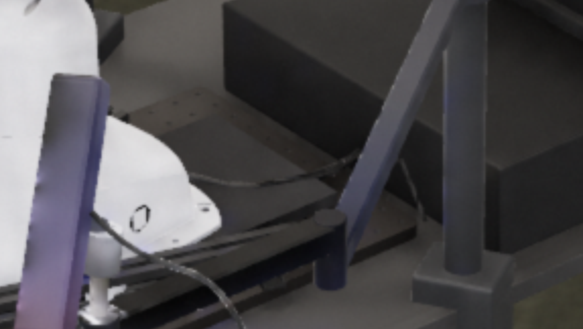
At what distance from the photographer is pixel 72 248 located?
2476mm

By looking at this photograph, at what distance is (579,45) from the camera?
336.2 centimetres

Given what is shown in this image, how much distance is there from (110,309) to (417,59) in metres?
0.430

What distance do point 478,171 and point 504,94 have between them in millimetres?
184

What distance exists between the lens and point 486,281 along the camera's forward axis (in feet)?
10.362

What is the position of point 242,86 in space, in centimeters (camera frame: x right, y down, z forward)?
(-4.3, -6.9, 345.6)

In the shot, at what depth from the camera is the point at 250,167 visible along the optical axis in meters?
3.320

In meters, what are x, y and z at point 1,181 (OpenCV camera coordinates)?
(-0.230, 0.014, 3.122)

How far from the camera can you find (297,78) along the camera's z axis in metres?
3.381

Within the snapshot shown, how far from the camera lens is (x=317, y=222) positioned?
2.643 meters

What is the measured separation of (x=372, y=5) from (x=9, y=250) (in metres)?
0.461

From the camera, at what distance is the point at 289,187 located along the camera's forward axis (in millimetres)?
3290

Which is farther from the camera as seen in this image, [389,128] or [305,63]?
[305,63]

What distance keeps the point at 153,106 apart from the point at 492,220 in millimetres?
373

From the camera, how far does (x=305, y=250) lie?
8.633ft

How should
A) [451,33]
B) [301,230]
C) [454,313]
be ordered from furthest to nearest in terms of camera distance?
[454,313]
[451,33]
[301,230]

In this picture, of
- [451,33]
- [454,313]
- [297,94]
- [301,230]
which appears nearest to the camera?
[301,230]

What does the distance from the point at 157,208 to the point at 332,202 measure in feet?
0.542

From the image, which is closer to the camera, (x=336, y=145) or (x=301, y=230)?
(x=301, y=230)

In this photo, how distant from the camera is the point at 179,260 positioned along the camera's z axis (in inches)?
124.68

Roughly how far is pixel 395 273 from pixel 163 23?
18.95 inches

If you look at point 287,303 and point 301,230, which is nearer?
point 301,230

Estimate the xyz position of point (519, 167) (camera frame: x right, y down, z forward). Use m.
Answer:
(0.185, 0.002, 3.198)
